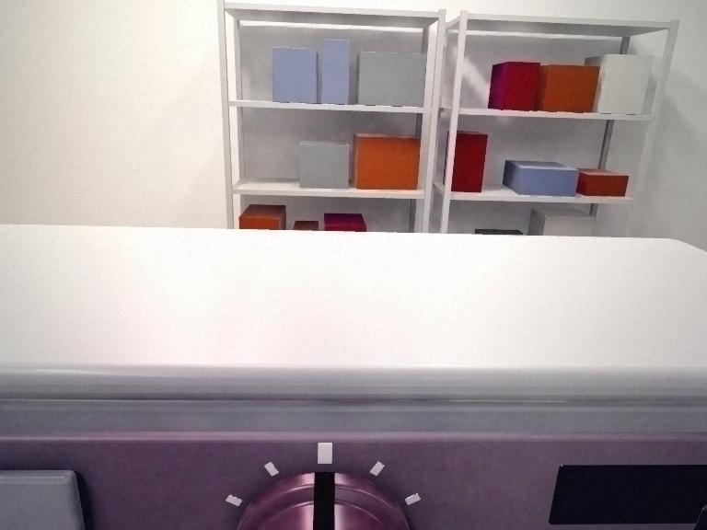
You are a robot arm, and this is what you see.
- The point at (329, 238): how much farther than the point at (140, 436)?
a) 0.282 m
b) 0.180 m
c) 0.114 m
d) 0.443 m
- c) 0.114 m
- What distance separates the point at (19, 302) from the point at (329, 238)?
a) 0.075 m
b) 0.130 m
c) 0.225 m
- b) 0.130 m
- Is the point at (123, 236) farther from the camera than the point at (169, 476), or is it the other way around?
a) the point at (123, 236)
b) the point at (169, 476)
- a) the point at (123, 236)
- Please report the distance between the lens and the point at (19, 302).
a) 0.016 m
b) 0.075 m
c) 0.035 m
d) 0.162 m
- d) 0.162 m
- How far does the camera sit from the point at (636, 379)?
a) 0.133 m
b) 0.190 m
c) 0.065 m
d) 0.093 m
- a) 0.133 m
